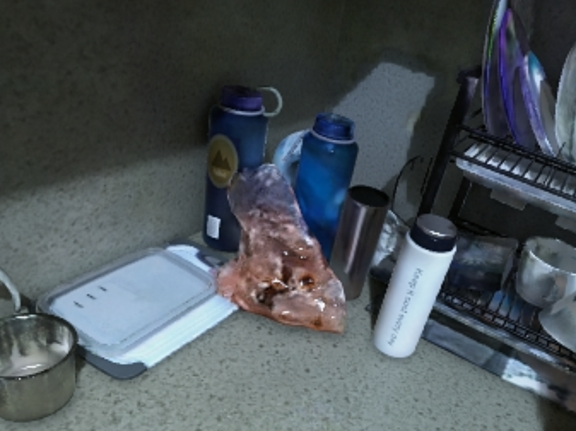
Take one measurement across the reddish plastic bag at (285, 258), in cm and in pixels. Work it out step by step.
Physical size ≈ 22.4 cm
Edges: (279, 323), (292, 190)
Size in pixels = √((292 - 279)² + (323 - 190)²) = 134 px
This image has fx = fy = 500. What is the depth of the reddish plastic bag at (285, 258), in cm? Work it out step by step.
Depth = focal length · physical size / size in pixels = 500 · 22.4 / 134 = 83.6 cm
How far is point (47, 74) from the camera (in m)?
0.574
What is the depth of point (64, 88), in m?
0.598
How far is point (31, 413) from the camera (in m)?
0.551
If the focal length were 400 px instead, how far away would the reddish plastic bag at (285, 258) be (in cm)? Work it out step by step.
Depth = focal length · physical size / size in pixels = 400 · 22.4 / 134 = 66.9 cm
